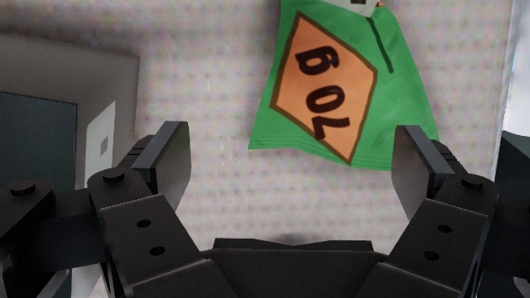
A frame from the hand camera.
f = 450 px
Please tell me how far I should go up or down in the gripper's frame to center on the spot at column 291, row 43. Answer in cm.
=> up: 2.2cm
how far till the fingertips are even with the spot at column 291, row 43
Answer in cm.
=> 7.2cm
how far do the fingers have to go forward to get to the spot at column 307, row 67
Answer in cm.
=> 6.6cm
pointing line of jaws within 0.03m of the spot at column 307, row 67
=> yes
